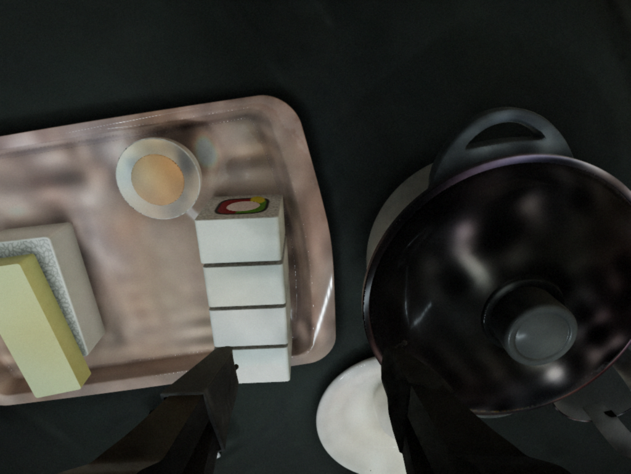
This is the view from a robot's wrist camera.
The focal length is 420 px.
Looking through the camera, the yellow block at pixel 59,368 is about 21.5 centimetres away.
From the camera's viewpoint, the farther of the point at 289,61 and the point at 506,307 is the point at 289,61.
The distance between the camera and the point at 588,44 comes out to 19.7 centimetres.
